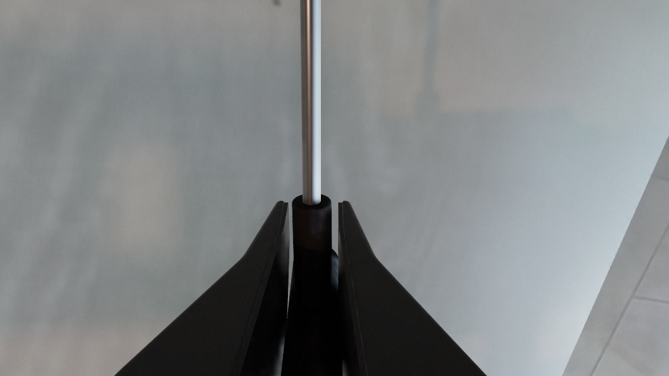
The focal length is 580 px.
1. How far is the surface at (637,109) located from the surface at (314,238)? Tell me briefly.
Around 7.8 inches, point to point.
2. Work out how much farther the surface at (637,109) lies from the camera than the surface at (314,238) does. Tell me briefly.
Roughly 5.3 inches farther from the camera.
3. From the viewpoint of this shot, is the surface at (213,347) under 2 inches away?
no
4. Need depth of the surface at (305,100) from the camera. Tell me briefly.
The camera is 4.5 inches from the surface at (305,100).
